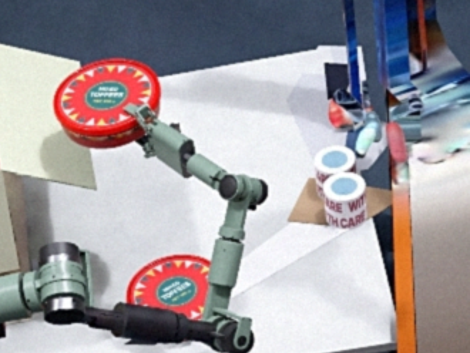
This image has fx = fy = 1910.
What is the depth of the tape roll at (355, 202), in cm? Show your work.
Actual span ≈ 10.0 cm
Opposite edges: (323, 193), (366, 193)
Span in the image = 366 − 323 = 43 px
Depth = focal length × actual span / span in the image = 1910 × 10.0 / 43 = 444.2 cm
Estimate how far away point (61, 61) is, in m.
4.639
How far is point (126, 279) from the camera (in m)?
4.668
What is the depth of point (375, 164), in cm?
588.8
